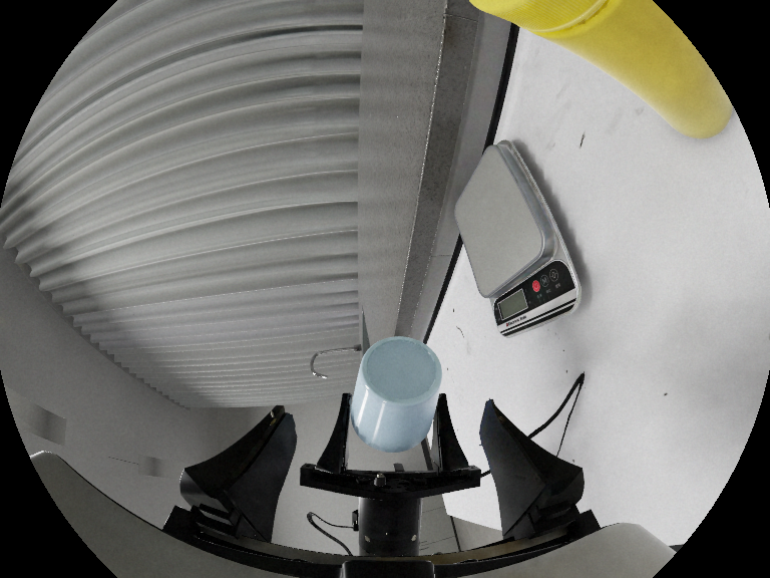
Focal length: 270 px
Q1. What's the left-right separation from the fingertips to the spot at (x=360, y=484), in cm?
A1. 2.1 cm left

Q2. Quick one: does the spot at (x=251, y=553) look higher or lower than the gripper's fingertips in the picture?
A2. Lower

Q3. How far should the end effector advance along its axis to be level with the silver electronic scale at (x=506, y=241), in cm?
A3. ~15.9 cm

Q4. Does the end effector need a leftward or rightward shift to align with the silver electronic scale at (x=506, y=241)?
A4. Right

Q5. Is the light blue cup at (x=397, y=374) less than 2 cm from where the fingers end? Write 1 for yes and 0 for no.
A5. 0

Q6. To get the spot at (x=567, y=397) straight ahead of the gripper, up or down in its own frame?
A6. Down

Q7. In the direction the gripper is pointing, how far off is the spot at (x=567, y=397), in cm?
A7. ~5.7 cm

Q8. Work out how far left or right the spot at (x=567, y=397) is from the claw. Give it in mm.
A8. 173 mm right

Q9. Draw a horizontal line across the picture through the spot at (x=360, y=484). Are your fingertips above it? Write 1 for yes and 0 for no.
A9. 1

